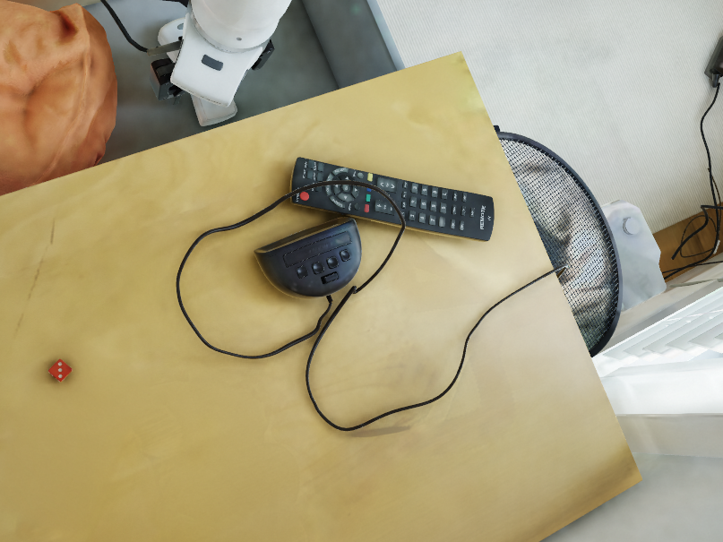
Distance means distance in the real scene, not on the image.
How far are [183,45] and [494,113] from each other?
3.619 ft

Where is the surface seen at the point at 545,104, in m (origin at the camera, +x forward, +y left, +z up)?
(1.855, -0.406, 0.368)

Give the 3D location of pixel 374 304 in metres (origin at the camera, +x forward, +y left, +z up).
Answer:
(0.820, -0.013, -0.033)

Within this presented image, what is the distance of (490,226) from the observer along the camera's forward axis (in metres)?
0.847

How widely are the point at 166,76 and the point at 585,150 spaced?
47.38 inches

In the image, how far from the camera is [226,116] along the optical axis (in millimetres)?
1019

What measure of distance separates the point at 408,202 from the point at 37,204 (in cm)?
34.5

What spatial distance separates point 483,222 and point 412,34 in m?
1.028

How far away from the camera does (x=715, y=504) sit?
76.0 centimetres

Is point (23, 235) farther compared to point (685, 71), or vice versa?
point (685, 71)

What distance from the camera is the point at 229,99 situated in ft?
2.711

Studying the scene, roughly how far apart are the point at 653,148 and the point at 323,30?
44.15 inches

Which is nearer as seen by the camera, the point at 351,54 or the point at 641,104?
the point at 351,54

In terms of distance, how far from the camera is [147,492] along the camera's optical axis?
2.351 feet

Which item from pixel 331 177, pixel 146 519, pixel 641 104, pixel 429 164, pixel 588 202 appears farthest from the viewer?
pixel 641 104

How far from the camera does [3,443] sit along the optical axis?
68.4 centimetres

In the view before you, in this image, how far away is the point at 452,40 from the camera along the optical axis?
5.908 ft

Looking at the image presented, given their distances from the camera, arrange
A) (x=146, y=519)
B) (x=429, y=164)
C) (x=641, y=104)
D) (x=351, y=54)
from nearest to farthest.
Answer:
(x=146, y=519)
(x=429, y=164)
(x=351, y=54)
(x=641, y=104)

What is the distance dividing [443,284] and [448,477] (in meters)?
0.192

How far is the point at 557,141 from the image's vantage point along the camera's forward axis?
185.0 cm

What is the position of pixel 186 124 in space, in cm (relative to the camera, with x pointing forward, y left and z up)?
(102.1, 21.5, 18.1)

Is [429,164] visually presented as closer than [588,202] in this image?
Yes

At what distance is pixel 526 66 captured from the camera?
6.086ft
